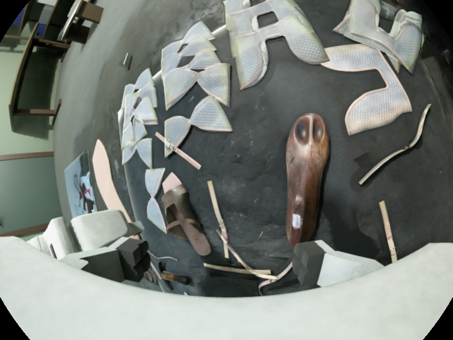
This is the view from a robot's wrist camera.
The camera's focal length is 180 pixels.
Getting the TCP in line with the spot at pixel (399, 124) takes 34.2cm right and 12.8cm up.
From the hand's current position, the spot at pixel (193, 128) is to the left.
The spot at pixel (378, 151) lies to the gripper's right.
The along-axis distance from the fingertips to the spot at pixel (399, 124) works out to 14.7cm.
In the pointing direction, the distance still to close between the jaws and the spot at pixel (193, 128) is 37.1cm.
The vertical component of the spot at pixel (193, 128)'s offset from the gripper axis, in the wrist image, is 13.3cm up.
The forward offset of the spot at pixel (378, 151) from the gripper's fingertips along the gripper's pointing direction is 17.4cm.
